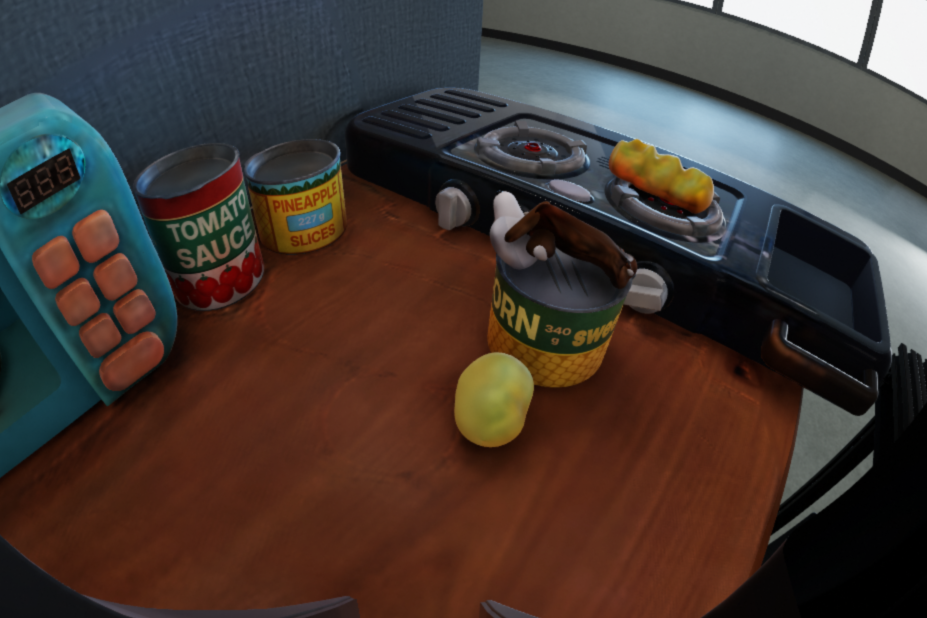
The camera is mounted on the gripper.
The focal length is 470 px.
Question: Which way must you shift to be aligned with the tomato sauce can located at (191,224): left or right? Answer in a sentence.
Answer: Compared with the jaws, the tomato sauce can located at (191,224) is off to the left.

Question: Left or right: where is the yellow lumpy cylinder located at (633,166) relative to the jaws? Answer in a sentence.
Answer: With respect to the fingers, the yellow lumpy cylinder is located on the right.

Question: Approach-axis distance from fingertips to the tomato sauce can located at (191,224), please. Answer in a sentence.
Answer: Measured along the approach axis, the fingertips are short of the tomato sauce can located at (191,224) by 15.4 cm.

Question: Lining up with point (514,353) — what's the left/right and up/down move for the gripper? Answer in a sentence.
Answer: The in-plane displacement between the gripper axis and point (514,353) amounts to 3.9 cm right and 1.8 cm up.

